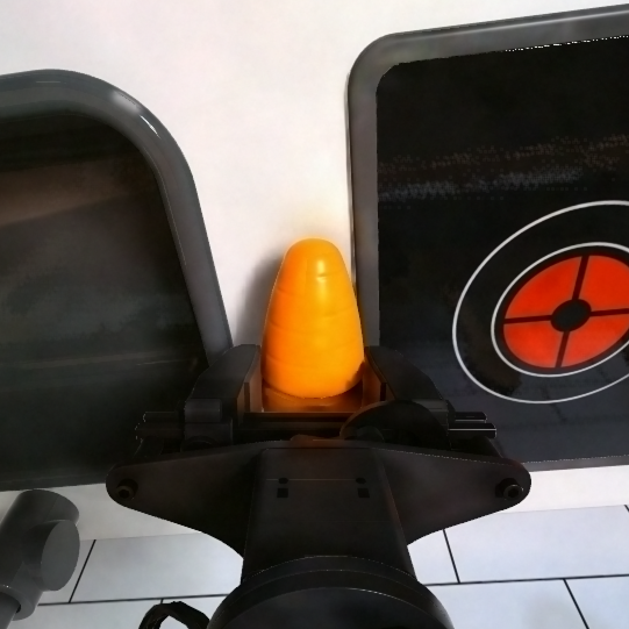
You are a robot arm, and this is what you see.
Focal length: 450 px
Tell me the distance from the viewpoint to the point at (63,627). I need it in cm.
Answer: 21.6 centimetres
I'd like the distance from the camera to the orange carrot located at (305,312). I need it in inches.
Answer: 5.4 inches
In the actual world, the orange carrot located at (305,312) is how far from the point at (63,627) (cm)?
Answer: 21.0 centimetres
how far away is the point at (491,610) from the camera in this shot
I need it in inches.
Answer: 8.3 inches
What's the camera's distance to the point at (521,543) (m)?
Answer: 0.236 metres
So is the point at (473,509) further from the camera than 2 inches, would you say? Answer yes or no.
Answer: Yes
